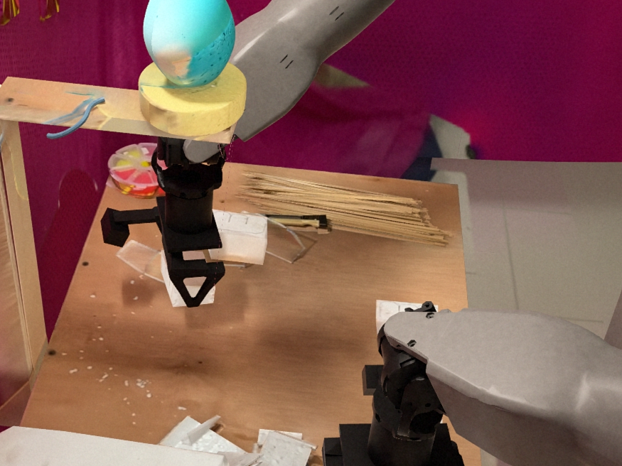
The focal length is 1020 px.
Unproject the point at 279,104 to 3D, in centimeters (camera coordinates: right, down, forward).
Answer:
(-3.5, -14.2, 112.7)

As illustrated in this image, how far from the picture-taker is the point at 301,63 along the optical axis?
3.672 ft

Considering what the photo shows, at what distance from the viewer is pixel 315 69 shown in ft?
3.712

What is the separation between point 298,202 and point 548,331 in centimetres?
74.4

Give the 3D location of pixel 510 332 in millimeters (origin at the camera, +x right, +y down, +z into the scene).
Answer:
(151, 75, 772)

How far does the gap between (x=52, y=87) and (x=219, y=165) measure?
0.847 feet

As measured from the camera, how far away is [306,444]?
1.102m

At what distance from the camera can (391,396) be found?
32.75 inches

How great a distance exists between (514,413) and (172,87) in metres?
0.451

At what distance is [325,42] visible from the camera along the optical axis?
111.9 centimetres

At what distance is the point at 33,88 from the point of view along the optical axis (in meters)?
0.998

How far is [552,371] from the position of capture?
733mm

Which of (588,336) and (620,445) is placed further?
(588,336)

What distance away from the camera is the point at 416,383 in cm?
81.3

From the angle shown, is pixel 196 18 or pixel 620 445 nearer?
pixel 620 445

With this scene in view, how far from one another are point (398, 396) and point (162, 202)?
1.731 feet

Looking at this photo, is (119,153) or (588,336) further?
(119,153)
